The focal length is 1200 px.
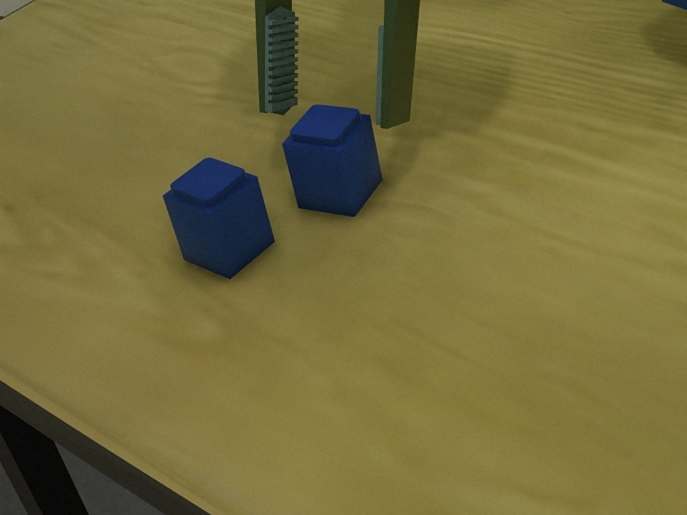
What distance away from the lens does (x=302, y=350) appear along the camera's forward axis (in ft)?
1.677

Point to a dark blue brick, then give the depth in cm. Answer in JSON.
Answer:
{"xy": [336, 172], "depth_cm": 56.7}

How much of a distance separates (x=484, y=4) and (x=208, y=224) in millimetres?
275

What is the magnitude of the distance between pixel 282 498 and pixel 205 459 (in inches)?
1.59

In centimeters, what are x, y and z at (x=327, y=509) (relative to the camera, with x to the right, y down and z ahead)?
(-0.6, 9.3, 44.0)

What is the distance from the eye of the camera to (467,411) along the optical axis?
0.466m

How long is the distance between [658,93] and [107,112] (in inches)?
12.40

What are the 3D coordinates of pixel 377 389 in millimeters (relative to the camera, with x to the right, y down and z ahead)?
(14, 53, 484)

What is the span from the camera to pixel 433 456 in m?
0.451

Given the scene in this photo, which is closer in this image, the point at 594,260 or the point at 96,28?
the point at 594,260

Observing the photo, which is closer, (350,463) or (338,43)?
(350,463)

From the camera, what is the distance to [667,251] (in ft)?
1.702

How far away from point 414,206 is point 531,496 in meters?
0.189

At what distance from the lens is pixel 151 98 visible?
71.2 cm

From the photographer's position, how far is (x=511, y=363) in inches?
18.97

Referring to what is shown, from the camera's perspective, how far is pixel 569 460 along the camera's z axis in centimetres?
43.7

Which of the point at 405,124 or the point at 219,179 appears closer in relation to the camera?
the point at 219,179

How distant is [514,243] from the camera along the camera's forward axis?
0.542 meters
